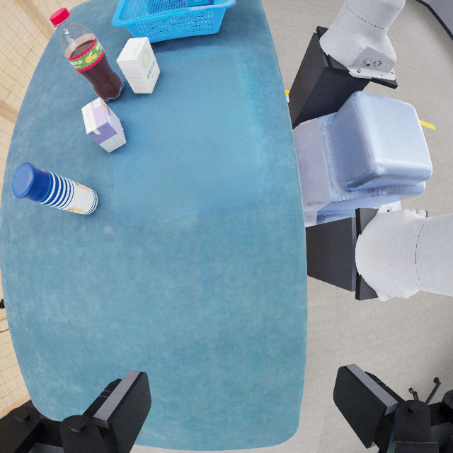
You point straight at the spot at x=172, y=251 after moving 0.10 m left and 0.05 m up.
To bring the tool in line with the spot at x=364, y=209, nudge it right.
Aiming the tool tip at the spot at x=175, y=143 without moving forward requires 0.10 m left and 0.25 m up.
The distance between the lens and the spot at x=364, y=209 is 0.37 m.
